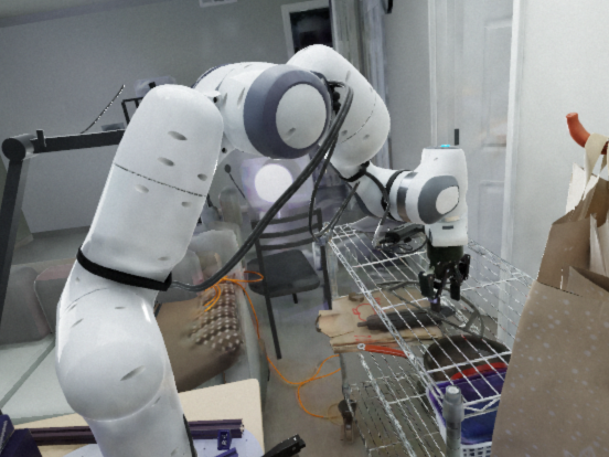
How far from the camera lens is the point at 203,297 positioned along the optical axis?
1.946 metres

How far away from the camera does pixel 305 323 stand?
2771 mm

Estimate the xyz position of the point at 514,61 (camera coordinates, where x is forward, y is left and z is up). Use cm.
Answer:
(135.2, -65.7, 52.4)

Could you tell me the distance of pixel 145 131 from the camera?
43.7cm

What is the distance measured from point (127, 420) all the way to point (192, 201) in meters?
0.253

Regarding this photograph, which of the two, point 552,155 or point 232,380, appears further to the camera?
point 232,380

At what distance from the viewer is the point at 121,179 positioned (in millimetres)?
441

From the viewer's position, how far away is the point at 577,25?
1069 mm

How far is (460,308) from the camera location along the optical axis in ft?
8.785

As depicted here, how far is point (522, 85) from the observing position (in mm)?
1362

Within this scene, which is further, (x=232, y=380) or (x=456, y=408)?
(x=232, y=380)

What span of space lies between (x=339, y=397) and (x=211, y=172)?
1.900 meters

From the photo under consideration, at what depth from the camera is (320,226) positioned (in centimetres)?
219.3

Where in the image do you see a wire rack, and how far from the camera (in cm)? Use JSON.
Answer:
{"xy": [448, 406], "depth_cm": 74.0}

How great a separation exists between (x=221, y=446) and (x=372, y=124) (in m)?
0.640

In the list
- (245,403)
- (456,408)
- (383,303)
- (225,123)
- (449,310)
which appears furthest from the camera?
(383,303)

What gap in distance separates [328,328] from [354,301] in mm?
195

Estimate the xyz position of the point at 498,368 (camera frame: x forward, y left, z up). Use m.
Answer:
(1.058, -0.479, -0.346)
